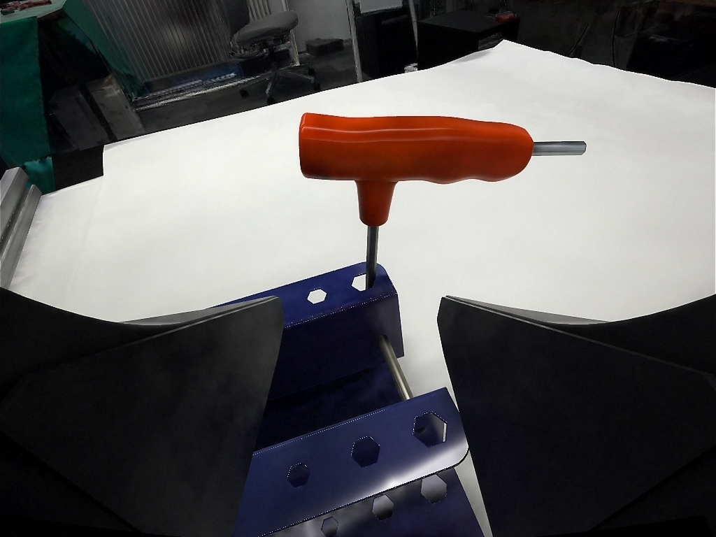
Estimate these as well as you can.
From the lens, the surface at (241, 281) is about 30.0 centimetres away.
The surface at (298, 335) lies at a distance from the surface at (133, 170) of about 42.2 centimetres.
Looking at the surface at (133, 170) and the surface at (268, 191), the one further back is the surface at (133, 170).
